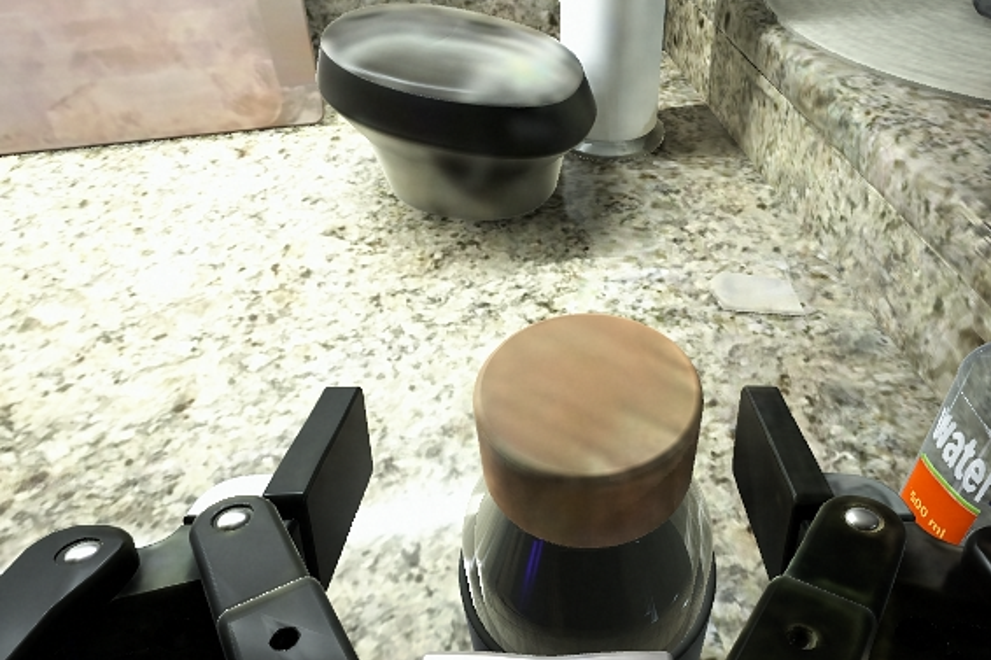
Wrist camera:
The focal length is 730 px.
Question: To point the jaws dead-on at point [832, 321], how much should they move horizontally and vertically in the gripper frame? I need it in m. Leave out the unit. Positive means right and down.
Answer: [0.190, 0.126]

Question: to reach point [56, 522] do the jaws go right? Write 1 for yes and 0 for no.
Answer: 0

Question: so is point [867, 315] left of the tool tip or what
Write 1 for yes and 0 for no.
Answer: 0

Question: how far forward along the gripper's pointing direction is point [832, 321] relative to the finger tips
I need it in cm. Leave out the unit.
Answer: 32.0

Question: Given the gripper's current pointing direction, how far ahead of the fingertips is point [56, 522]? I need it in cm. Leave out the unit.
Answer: 17.7

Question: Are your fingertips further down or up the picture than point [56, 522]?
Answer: up

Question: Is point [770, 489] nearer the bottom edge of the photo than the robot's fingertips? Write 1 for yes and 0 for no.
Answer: 1

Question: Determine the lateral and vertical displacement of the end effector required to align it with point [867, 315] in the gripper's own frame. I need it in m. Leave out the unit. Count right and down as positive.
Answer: [0.215, 0.124]

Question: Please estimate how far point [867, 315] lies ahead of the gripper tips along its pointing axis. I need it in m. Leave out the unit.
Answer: 0.324

